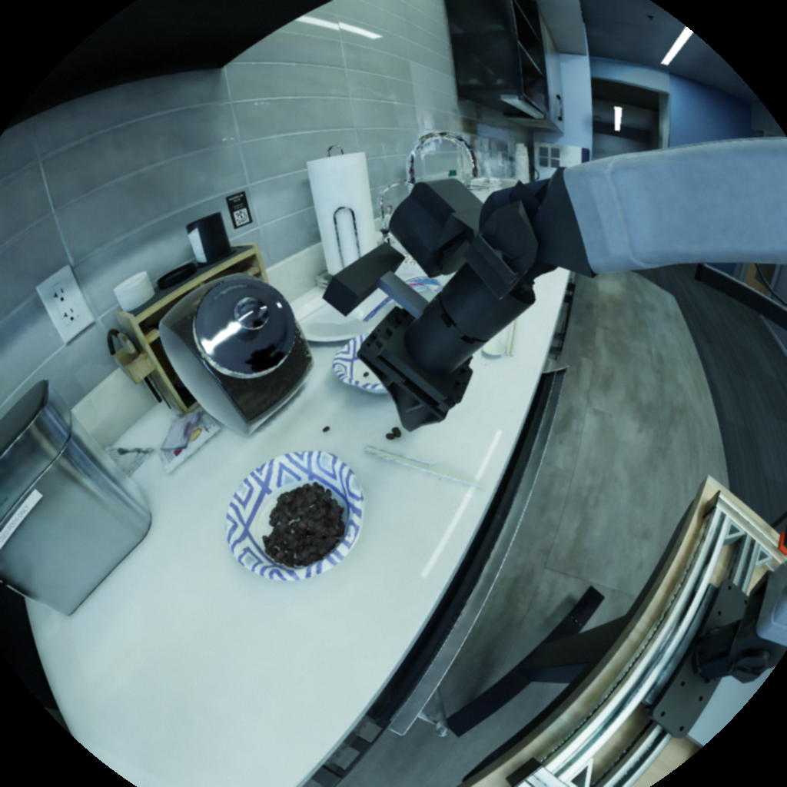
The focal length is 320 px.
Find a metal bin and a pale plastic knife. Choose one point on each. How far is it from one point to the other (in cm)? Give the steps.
Metal bin: pixel (74, 533), depth ≈ 21.8 cm
Pale plastic knife: pixel (412, 464), depth ≈ 36.6 cm
Offset in the image plane ≈ 39.8 cm
Depth offset = 36.6 - 21.8 = 14.8 cm
Total distance = √(offset in the image plane² + depth offset²) = √(39.8² + 14.8²) = 42.5 cm
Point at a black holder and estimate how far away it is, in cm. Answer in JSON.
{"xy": [213, 244], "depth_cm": 45.0}
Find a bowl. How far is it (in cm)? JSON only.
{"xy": [241, 530], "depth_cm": 29.2}
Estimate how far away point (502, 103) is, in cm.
120.7
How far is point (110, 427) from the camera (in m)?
0.435
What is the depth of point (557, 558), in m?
0.979
